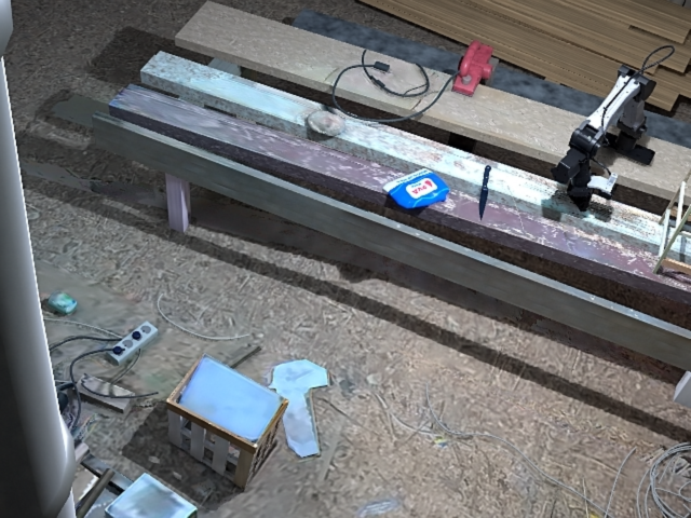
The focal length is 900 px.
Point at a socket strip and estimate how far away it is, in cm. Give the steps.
Location: (141, 331)
Edges: (110, 360), (153, 325)
Span in the image = sqrt((153 - 110)**2 + (360 - 325)**2) = 55 px
Real span ~ 18.2 cm
Distance from the camera = focal length * real span / span in the image = 900 * 18.2 / 55 = 297.8 cm
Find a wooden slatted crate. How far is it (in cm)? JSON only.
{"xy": [244, 475], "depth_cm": 263.9}
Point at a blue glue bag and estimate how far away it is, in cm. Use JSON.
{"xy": [423, 188], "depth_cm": 271.5}
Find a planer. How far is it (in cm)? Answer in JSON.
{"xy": [468, 83], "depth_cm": 309.2}
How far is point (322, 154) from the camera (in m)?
2.825
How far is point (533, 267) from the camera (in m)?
3.178
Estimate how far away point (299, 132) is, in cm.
293.8
